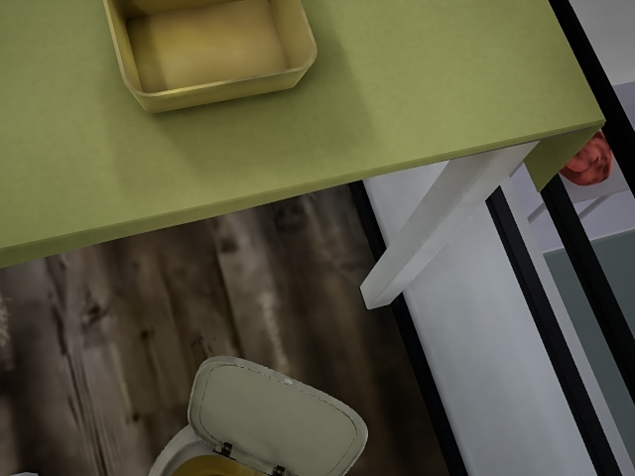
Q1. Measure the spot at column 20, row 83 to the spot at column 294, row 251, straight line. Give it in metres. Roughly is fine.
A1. 0.8 m

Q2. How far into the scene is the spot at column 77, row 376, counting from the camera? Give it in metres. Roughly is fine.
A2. Depth: 1.3 m.

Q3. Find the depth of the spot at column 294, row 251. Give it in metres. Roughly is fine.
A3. Its depth is about 1.4 m.

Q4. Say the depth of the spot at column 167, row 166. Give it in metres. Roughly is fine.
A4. The depth is 0.6 m.

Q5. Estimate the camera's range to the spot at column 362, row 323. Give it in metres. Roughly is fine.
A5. Looks like 1.4 m.

